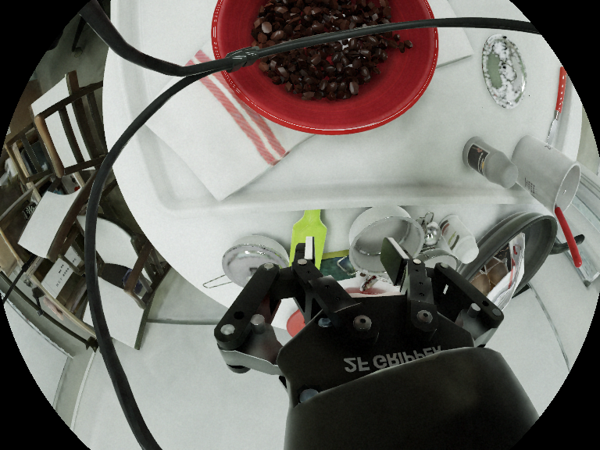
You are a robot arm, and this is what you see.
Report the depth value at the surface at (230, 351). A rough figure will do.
The camera is 7 cm from the surface at (230, 351).
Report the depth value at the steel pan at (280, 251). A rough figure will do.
The camera is 28 cm from the steel pan at (280, 251).
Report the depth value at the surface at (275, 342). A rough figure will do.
The camera is 7 cm from the surface at (275, 342).
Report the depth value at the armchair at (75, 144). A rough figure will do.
The camera is 39 cm from the armchair at (75, 144).
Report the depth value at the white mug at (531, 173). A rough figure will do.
The camera is 15 cm from the white mug at (531, 173).
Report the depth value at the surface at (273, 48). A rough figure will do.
The camera is 9 cm from the surface at (273, 48).
